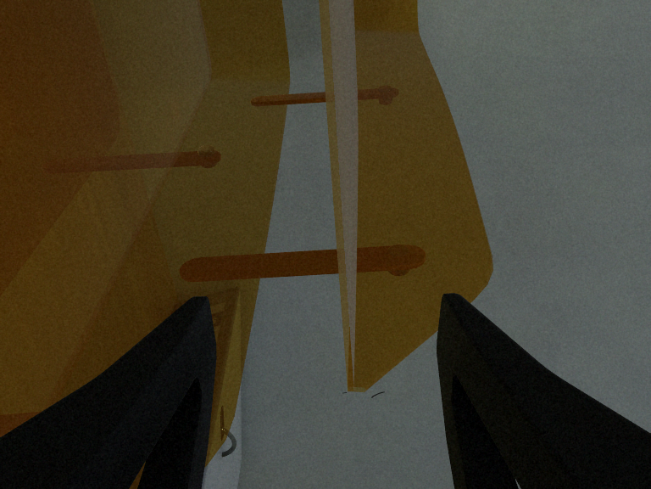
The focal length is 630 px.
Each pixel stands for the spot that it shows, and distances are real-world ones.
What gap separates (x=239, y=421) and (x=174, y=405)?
64.6 cm

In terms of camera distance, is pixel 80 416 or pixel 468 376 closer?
pixel 80 416

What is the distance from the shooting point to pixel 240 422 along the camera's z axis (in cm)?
71.9

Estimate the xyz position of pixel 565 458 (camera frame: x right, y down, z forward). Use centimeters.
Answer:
(2.3, 2.1, 6.1)

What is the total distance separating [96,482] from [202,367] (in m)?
0.043

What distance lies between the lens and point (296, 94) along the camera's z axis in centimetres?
36.9

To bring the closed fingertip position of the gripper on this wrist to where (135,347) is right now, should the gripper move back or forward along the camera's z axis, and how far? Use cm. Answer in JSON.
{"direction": "back", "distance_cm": 2.7}

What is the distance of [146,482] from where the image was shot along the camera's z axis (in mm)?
97

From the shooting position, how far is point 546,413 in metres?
0.069

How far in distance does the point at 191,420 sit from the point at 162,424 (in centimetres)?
1.9

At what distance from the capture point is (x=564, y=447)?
6.2 centimetres

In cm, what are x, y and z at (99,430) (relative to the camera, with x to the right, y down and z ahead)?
(-2.4, 2.0, 6.7)

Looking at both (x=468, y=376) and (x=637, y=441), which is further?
(x=468, y=376)

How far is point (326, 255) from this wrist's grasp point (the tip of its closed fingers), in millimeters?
113

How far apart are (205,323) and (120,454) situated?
0.041m

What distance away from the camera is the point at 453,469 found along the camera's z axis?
0.346 feet

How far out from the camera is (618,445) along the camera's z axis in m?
0.063

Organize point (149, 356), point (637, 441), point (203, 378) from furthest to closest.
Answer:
point (203, 378) > point (149, 356) > point (637, 441)

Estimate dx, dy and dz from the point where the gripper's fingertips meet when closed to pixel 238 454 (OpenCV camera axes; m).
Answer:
(-0.101, 0.229, 0.610)

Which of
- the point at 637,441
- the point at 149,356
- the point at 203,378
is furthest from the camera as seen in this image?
the point at 203,378

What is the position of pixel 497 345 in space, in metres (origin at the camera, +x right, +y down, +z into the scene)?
(0.024, 0.014, 0.088)

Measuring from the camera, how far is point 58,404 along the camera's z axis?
73mm

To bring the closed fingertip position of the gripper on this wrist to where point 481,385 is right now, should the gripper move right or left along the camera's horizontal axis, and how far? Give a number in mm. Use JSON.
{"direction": "right", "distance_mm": 21}

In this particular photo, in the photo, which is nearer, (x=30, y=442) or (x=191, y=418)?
(x=30, y=442)

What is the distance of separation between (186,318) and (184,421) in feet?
0.057

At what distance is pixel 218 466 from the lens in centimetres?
52.1

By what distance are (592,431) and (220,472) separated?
525 millimetres
